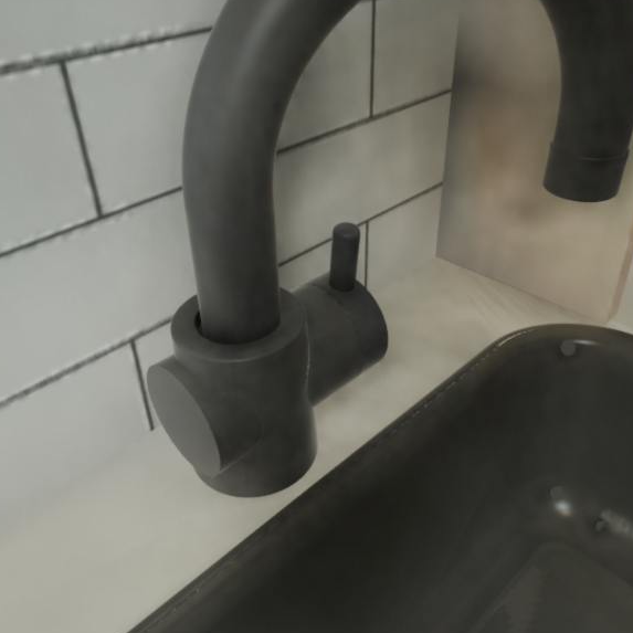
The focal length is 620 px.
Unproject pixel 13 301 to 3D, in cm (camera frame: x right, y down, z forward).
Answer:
(-7.0, -0.4, 14.3)

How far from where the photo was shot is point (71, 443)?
172 millimetres

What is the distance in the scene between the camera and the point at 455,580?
206 millimetres

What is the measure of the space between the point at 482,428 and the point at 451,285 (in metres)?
0.068

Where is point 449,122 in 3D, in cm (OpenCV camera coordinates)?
(5.1, -7.4, 23.6)

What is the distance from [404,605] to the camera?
19.3cm

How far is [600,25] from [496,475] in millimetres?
143

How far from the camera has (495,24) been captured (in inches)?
8.11

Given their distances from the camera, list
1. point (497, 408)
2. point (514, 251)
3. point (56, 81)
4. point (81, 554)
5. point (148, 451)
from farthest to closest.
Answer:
1. point (514, 251)
2. point (497, 408)
3. point (148, 451)
4. point (81, 554)
5. point (56, 81)

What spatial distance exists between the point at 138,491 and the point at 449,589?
0.346 ft

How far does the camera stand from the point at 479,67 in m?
0.217

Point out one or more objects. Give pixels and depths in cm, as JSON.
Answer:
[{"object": "tap lever", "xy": [372, 323], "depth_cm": 17.6}, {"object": "tap spout", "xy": [601, 87], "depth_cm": 15.8}, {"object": "faucet", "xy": [220, 428], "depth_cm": 14.6}]

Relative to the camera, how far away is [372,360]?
7.13 inches

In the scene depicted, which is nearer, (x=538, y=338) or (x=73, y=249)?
(x=73, y=249)

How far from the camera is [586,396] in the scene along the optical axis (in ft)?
0.709

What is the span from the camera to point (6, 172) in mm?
130

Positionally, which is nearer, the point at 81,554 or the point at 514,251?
the point at 81,554

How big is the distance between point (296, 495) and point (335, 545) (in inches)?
0.64
